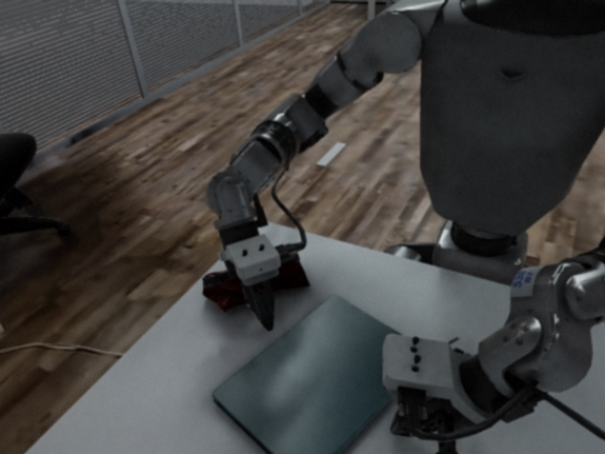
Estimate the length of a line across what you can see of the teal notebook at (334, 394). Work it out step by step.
Real span ≈ 15.1 cm
Edges: (277, 339), (366, 425)
Apparent span = sqrt((366 - 277)^2 + (425 - 339)^2) = 124 px
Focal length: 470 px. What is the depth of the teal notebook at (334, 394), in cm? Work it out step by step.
Depth = focal length * real span / apparent span = 470 * 15.1 / 124 = 57.2 cm
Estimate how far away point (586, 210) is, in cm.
199.3
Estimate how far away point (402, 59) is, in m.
0.548
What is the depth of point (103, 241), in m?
2.113
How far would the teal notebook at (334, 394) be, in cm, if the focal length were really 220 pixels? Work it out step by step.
Depth = focal length * real span / apparent span = 220 * 15.1 / 124 = 26.8 cm
